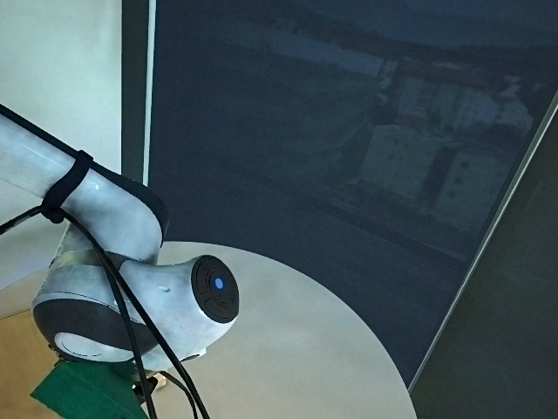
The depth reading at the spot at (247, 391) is 70.9cm.
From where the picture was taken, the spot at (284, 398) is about 71.2cm away.
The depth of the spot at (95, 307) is 27.8cm.
